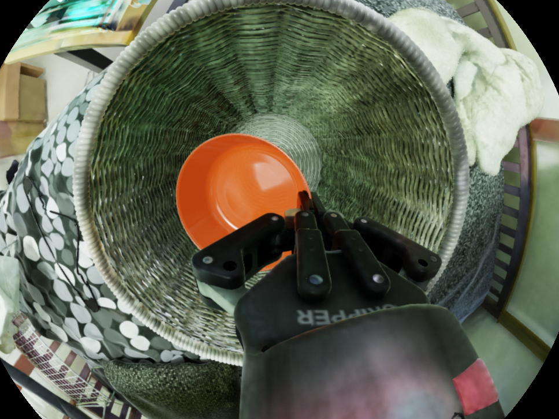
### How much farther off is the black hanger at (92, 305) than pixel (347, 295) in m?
0.285

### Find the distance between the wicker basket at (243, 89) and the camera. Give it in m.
0.200

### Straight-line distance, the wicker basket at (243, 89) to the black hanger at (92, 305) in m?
0.603

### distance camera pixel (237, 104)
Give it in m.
0.244

